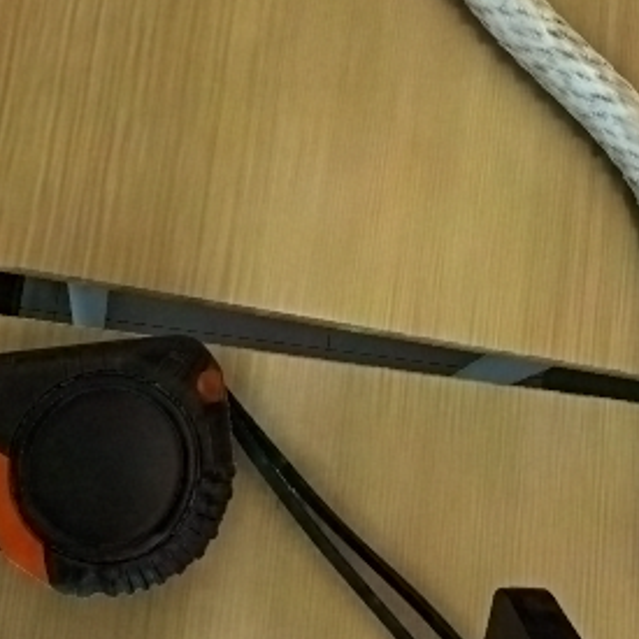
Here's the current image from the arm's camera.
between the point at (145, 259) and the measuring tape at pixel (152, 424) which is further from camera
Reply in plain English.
Given the point at (145, 259) and the measuring tape at pixel (152, 424), the farther one from the lens is the point at (145, 259).

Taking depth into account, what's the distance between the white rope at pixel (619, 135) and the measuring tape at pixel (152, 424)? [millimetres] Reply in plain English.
The Euclidean distance from the white rope at pixel (619, 135) to the measuring tape at pixel (152, 424) measures 191 mm.

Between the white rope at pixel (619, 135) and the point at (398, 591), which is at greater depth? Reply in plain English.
Of the pair the white rope at pixel (619, 135) and the point at (398, 591), the one farther out is the white rope at pixel (619, 135).

